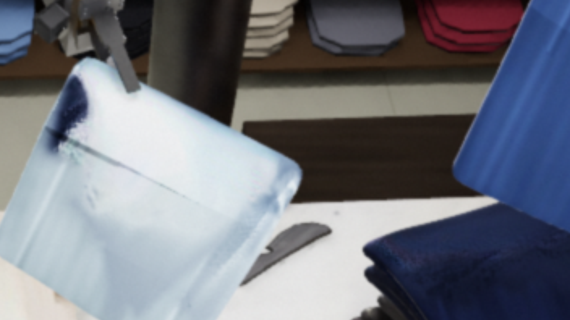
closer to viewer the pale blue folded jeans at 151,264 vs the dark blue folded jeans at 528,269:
The pale blue folded jeans.
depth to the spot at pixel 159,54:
1703 millimetres.
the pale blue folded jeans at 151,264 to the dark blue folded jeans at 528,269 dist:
395 millimetres.
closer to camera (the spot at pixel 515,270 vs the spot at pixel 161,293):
The spot at pixel 161,293.
